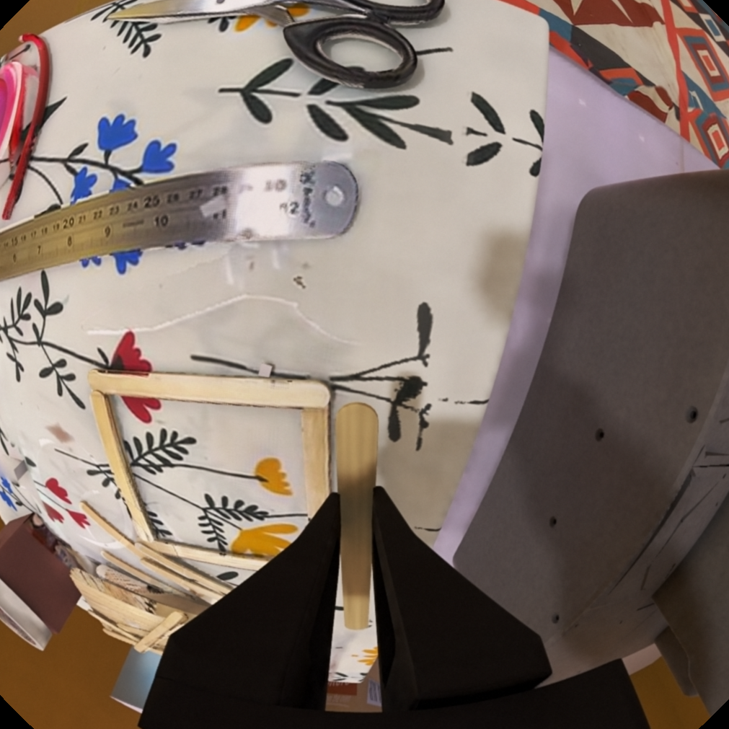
Depth to pixel (390,512), please.
A. 3.3 inches B. 1.1 inches C. 1.9 inches D. 5.7 inches
A
Need the camera-distance difference: pixel (59,564) minus the steel ruler at (145,209).
A. 2.3 inches B. 1.4 inches
A
How far from the camera would you say the black handled scissors at (314,36) is?
A. 6.0 inches B. 3.2 inches
B
How far off is the black handled scissors at (314,36) from the steel ruler at (145,209)?
A. 3.6 inches B. 6.3 inches
A
How far back from the lens is the wooden popsicle stick at (353,549)?
A. 7.8 inches B. 4.5 inches
B
Give me the range from the camera to pixel (682,559).
A. 5.9 inches B. 12.2 inches
A
